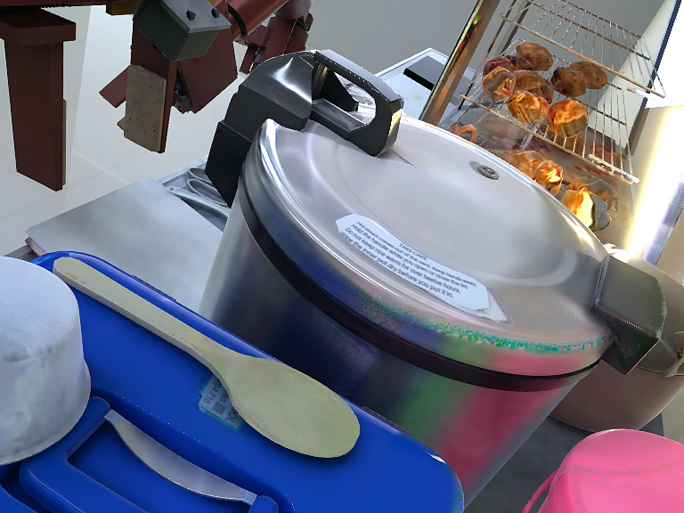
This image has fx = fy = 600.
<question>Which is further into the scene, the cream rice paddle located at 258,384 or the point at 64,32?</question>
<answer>The cream rice paddle located at 258,384 is farther.</answer>
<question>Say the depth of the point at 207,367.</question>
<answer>I'd say 0.363 m.</answer>
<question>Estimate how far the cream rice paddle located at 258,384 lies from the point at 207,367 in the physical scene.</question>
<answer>approx 0.033 m</answer>
